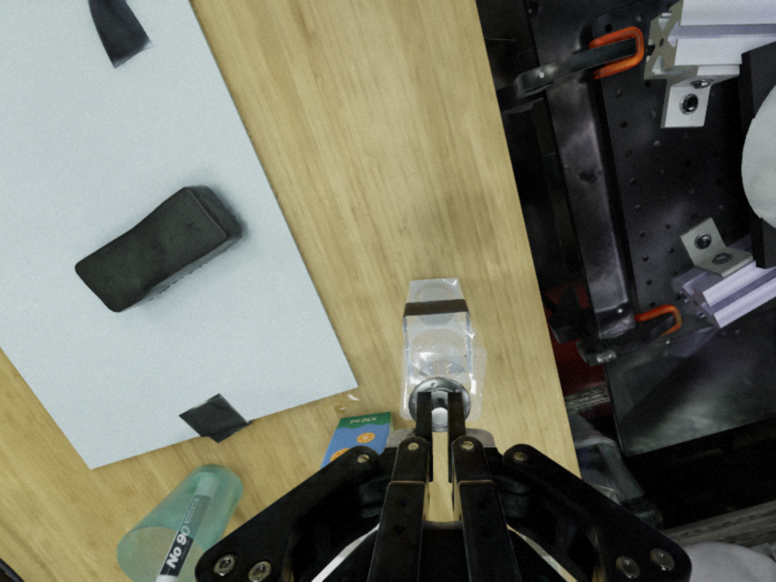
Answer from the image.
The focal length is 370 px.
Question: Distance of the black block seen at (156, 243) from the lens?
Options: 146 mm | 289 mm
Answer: 289 mm

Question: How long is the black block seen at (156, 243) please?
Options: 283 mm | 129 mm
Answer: 129 mm

